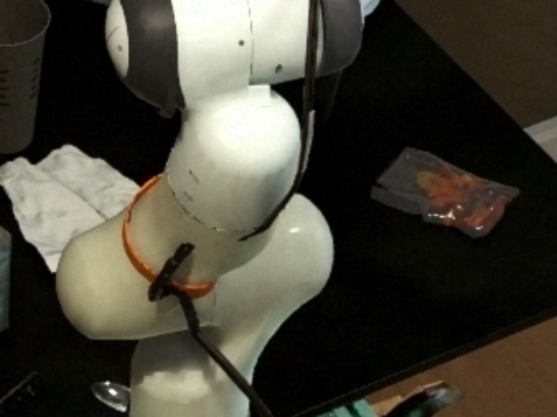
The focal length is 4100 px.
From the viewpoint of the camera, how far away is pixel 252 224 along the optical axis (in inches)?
138.23

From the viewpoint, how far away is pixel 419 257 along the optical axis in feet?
14.389

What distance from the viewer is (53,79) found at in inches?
180.23

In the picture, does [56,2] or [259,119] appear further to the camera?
[56,2]

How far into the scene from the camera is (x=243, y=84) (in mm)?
3436

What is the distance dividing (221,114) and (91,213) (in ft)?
3.197

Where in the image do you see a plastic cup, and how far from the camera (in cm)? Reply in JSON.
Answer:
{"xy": [4, 63], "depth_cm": 437.1}

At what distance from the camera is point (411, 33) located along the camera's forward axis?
15.307ft

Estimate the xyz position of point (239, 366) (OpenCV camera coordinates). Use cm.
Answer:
(-3.5, 14.4, 373.6)

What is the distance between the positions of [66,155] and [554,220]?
535 millimetres

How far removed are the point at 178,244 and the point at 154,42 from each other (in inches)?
9.55

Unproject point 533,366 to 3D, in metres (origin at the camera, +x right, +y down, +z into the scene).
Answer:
(0.330, 0.205, 5.322)

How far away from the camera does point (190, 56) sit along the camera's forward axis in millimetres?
3404

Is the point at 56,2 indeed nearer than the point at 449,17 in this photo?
Yes

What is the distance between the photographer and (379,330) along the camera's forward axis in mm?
4299

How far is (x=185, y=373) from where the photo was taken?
374.7cm

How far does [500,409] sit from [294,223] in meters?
1.612
